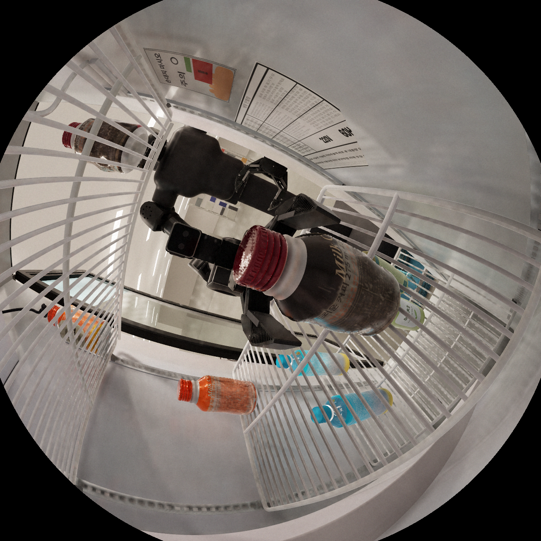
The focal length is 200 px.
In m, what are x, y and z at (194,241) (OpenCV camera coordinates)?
(-0.105, -0.040, 0.259)

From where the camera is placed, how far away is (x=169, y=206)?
68.1 cm

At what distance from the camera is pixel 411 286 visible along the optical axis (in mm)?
913

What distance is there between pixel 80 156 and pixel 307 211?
186 millimetres

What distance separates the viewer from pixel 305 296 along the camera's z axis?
112 mm

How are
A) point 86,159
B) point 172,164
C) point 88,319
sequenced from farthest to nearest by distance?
1. point 172,164
2. point 88,319
3. point 86,159

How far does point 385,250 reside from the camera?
922 mm

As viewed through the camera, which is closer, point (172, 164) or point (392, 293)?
point (392, 293)

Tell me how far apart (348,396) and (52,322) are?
415mm

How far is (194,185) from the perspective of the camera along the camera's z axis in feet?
2.15

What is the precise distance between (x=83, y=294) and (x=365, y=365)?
3.741 feet

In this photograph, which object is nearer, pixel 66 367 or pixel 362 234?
pixel 66 367

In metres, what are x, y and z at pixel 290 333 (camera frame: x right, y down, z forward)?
(0.017, 0.055, 0.167)

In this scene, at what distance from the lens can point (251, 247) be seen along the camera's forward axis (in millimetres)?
108

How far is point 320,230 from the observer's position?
3.494 feet

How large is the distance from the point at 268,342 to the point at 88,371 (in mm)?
270

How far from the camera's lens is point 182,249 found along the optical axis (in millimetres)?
253

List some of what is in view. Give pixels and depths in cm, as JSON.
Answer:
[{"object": "orange capped bottle", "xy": [221, 396], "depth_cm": 26.4}]
